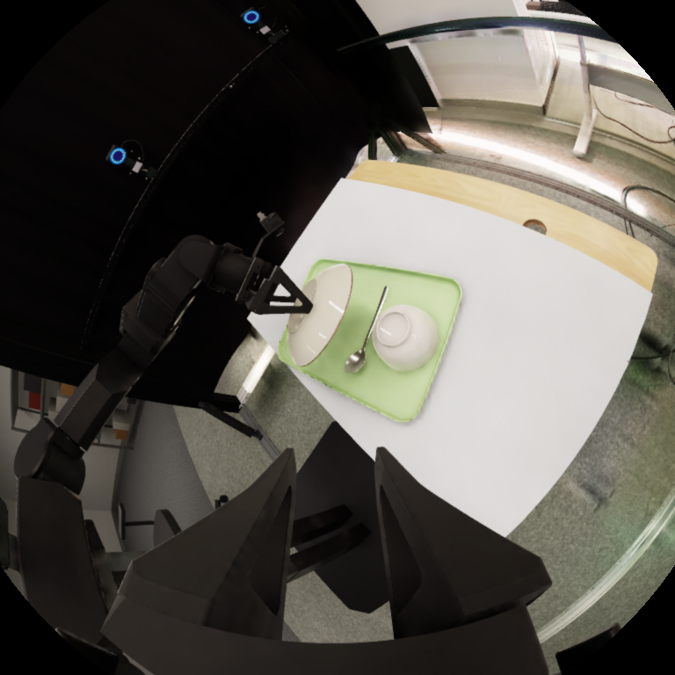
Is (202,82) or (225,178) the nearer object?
(202,82)

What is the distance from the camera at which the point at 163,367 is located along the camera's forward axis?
1458mm

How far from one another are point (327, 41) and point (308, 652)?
5.344 ft

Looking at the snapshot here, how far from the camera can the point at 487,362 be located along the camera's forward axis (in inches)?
15.50

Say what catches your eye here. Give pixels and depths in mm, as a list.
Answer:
- metal spoon (356,360): 532 mm
- bowl (413,338): 418 mm
- beige plate (327,293): 388 mm

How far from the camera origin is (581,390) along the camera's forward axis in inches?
11.50

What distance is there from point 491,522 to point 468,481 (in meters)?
0.081

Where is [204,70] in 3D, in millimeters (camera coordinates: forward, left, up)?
(752, 603, 1207)

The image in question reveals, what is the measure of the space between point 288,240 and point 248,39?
1.213m

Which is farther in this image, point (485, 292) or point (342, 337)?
point (342, 337)

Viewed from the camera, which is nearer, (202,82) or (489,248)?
(489,248)

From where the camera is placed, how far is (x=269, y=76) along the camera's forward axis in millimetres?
953

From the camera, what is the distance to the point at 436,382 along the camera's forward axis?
0.436 m

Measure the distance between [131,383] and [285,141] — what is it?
137.3cm

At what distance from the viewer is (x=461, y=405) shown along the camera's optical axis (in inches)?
15.76

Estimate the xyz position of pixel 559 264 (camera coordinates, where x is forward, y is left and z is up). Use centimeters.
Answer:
(34.9, -36.5, 12.1)

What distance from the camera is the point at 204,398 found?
4.817ft

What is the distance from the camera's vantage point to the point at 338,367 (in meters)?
0.556
